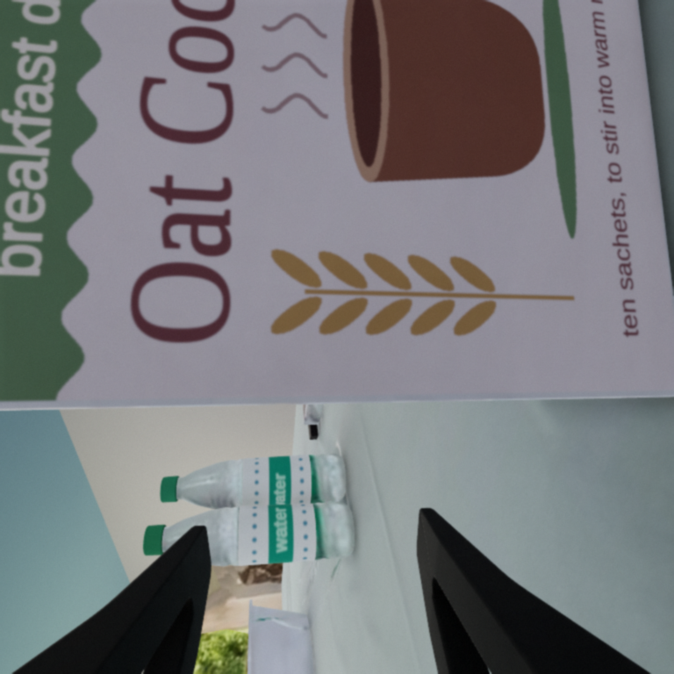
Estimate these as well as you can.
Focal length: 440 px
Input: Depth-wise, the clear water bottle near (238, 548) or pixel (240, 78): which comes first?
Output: pixel (240, 78)
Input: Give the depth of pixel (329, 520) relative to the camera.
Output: 51.1 cm
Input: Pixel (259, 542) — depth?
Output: 48.3 cm
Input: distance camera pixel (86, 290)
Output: 9.4 cm
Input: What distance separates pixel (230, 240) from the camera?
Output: 10.1 cm
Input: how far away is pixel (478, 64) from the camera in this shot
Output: 11.9 cm
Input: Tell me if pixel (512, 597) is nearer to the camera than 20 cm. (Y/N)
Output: Y
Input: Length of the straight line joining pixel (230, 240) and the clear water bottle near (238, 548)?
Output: 46.0 cm
